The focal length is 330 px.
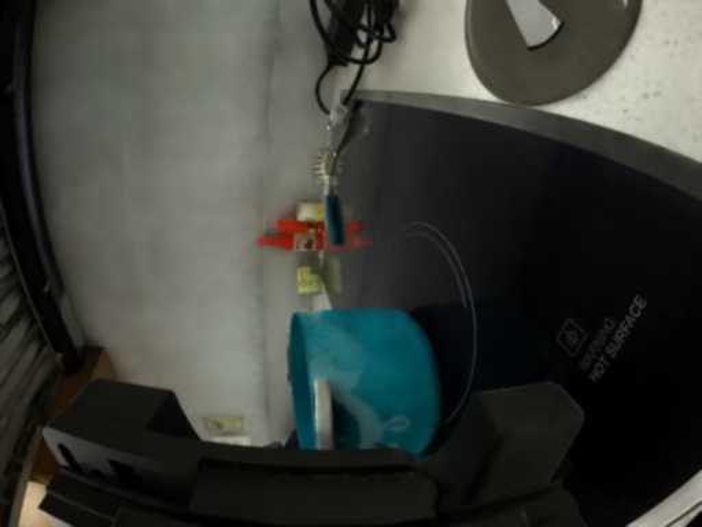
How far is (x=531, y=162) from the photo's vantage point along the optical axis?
116 mm

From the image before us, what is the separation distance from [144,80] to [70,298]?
1.522ft

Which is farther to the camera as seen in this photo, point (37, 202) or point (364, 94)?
point (37, 202)

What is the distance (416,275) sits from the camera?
22.0cm

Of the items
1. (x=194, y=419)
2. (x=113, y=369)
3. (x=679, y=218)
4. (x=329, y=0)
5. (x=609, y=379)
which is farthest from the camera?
(x=194, y=419)

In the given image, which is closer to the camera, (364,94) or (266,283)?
(364,94)

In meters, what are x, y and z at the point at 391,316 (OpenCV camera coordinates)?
(0.025, 0.033, 0.204)

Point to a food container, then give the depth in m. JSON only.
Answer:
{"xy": [307, 214], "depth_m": 0.503}

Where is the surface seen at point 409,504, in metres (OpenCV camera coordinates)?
(0.007, 0.028, 0.031)

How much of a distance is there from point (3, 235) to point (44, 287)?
127 mm

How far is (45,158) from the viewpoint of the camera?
375 mm

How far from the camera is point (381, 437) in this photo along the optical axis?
16.0 centimetres

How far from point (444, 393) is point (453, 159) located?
0.446 feet

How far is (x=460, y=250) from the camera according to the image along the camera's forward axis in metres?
0.17

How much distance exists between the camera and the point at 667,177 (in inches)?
2.36

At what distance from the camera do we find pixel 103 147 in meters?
0.41

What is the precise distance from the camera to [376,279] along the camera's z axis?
29.4cm

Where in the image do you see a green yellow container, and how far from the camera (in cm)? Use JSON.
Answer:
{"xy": [305, 286], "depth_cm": 54.0}

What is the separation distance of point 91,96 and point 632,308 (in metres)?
0.64
